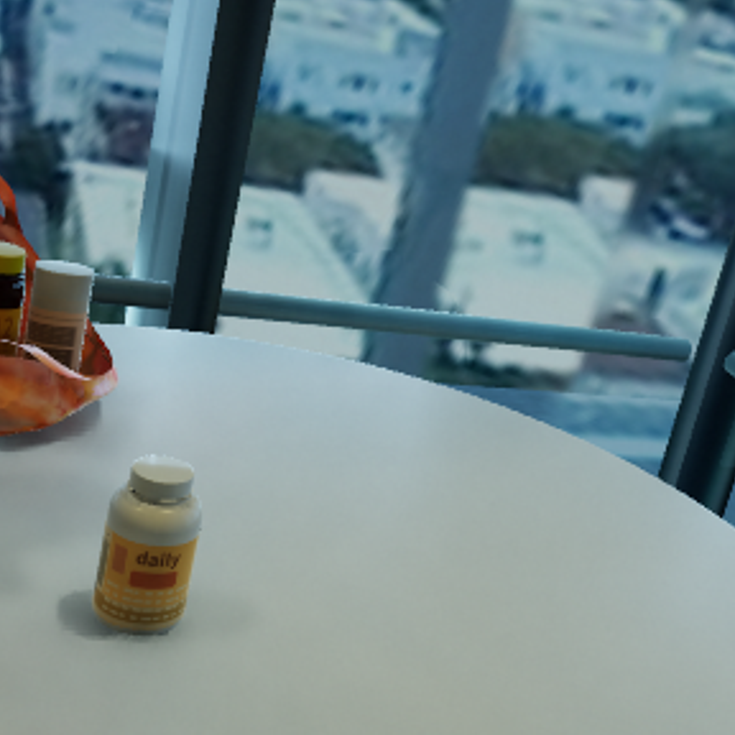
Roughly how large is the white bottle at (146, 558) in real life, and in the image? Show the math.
Real span ≈ 8.6 cm
Edge pixels: (134, 635), (157, 498)
Span in the image = sqrt((157 - 134)^2 + (635 - 498)^2) = 139 px
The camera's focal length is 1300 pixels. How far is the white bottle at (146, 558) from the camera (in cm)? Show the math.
Depth = focal length * real span / span in the image = 1300 * 8.6 / 139 = 80.4 cm
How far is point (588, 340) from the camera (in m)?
2.064
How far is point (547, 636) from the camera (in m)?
0.900
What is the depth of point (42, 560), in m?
0.832
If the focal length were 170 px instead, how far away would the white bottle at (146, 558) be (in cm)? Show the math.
Depth = focal length * real span / span in the image = 170 * 8.6 / 139 = 10.5 cm
